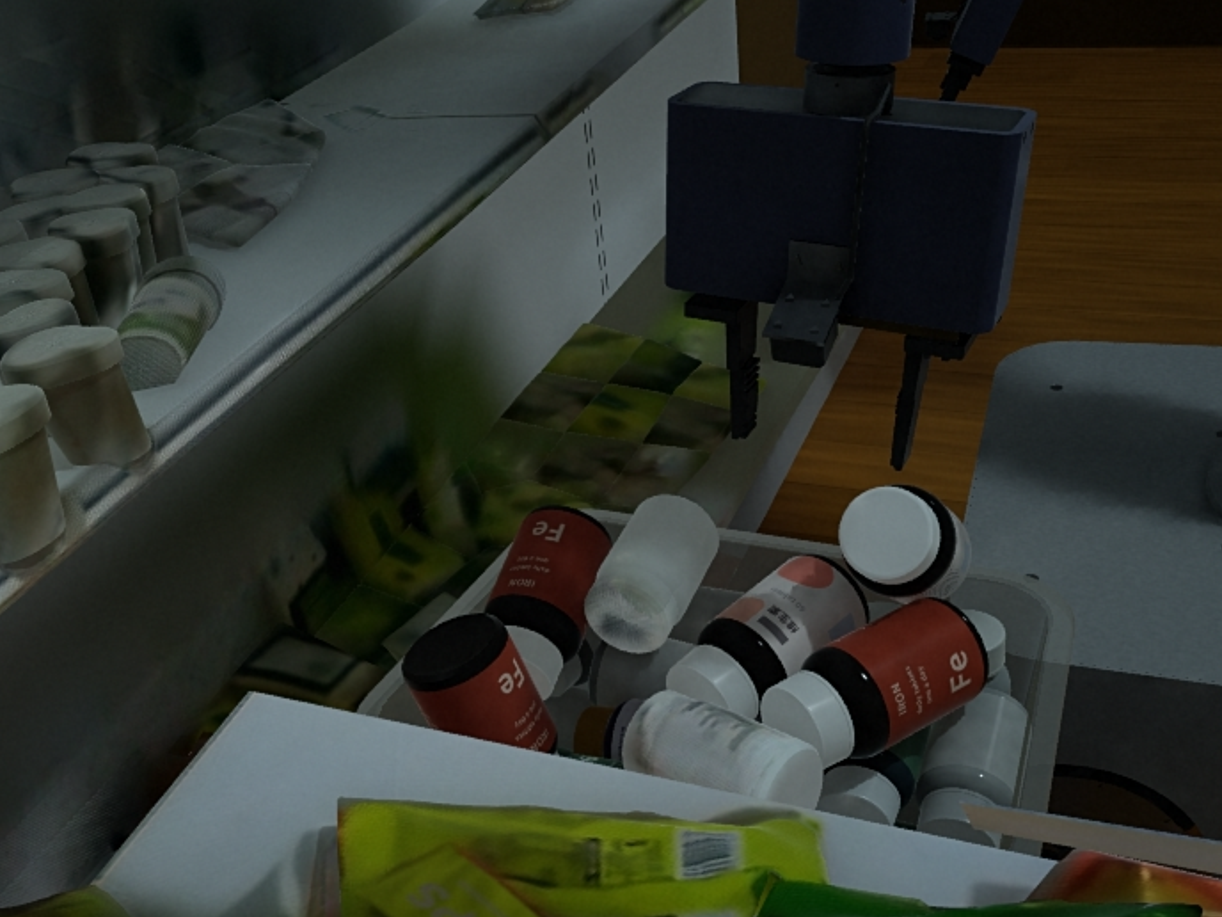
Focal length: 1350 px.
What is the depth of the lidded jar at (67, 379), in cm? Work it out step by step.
Real size ≈ 7.2 cm
Endpoints: (52, 328), (93, 463)
Size in the image = √((93 - 52)² + (463 - 328)²) = 141 px
Distance = focal length · real size / size in the image = 1350 · 7.2 / 141 = 68.9 cm
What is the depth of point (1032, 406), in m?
1.35
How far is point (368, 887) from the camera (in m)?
0.40
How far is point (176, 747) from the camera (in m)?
1.22
